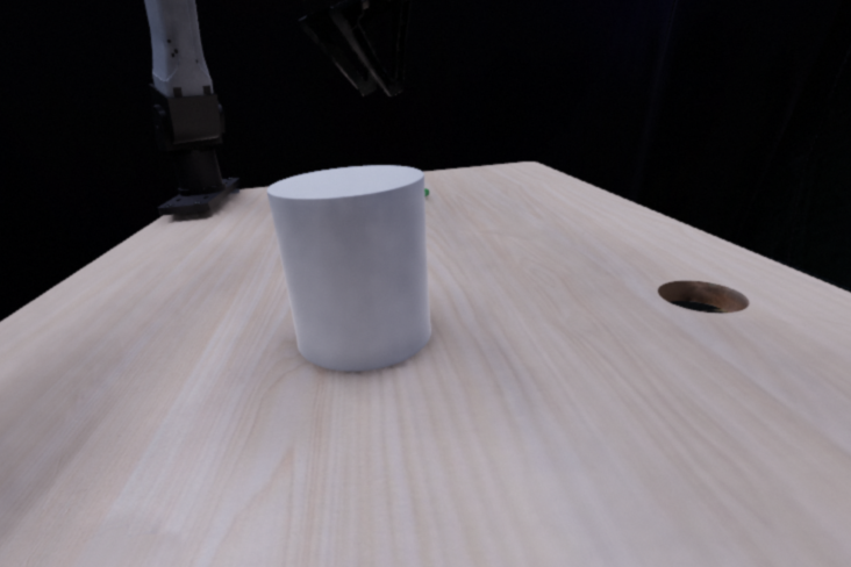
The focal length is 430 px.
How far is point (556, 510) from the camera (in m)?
0.155
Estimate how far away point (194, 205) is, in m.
0.583
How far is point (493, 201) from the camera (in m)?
0.539
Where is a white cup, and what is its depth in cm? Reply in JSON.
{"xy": [370, 251], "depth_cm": 20.7}
